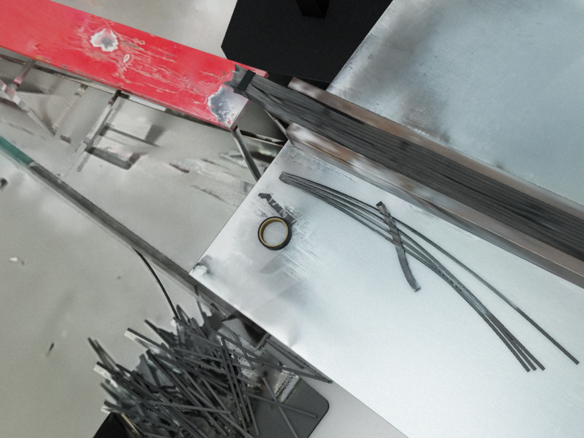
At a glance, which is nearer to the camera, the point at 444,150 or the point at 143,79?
the point at 444,150

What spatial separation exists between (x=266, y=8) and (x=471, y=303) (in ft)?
4.913

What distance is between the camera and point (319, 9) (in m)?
2.898

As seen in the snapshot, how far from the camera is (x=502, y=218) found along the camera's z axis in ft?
6.369

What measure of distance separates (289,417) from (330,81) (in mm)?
1130

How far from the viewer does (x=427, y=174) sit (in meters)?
1.986

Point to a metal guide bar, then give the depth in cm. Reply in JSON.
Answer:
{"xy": [504, 241], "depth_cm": 193.9}

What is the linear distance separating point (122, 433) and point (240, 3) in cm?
155.5

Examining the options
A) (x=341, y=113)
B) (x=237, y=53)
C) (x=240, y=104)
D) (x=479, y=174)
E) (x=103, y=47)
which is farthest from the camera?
(x=237, y=53)

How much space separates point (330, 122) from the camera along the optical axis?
2.088m

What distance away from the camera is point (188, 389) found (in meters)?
2.908

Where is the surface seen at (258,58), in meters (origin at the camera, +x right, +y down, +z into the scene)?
(-0.117, -0.563, 2.974)

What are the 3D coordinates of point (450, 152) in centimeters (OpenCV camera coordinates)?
(37.5, -15.8, 201.6)

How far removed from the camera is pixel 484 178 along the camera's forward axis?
195.1 centimetres

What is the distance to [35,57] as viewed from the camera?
2518 millimetres

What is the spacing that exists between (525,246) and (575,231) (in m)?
0.111

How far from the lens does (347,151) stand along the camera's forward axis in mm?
2084

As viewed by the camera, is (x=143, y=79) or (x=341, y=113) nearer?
(x=341, y=113)

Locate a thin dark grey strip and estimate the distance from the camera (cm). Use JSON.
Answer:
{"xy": [518, 311], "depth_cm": 194.8}

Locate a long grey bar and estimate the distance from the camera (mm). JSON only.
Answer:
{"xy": [75, 198], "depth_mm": 3256}
